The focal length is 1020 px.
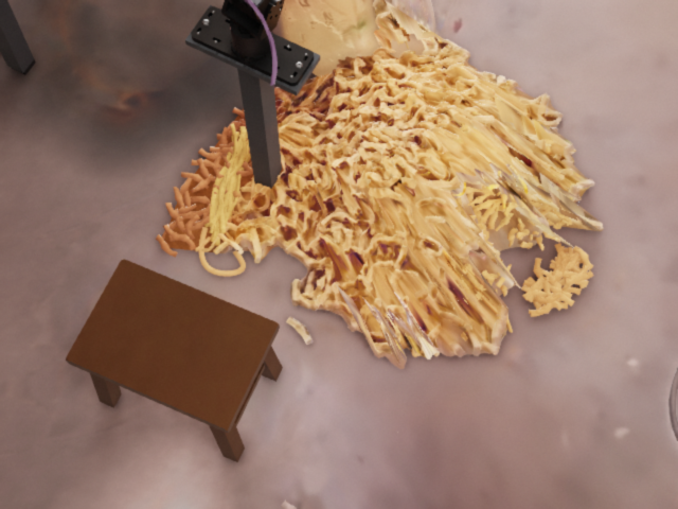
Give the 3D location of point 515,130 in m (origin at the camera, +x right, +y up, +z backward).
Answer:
(0.361, 0.253, -2.091)

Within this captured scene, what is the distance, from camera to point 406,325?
6.380 feet

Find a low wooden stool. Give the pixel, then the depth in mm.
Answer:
[186,351], 1708 mm

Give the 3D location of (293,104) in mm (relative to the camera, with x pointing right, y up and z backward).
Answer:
(-95, 318, -2164)

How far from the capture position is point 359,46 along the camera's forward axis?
214.2 centimetres

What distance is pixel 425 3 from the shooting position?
7.308 ft

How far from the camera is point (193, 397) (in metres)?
1.677

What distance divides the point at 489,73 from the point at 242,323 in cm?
86.1

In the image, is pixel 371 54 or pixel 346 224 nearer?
pixel 346 224

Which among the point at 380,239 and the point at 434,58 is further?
the point at 434,58

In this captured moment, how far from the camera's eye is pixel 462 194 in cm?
187.8

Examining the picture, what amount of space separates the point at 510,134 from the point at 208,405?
2.702ft

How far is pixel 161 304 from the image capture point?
5.712ft

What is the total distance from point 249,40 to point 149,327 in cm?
50.6

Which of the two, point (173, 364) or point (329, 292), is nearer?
point (173, 364)

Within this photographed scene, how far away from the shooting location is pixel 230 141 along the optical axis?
85.30 inches

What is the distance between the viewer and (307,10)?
209.4 centimetres

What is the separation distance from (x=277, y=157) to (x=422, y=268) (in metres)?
0.359
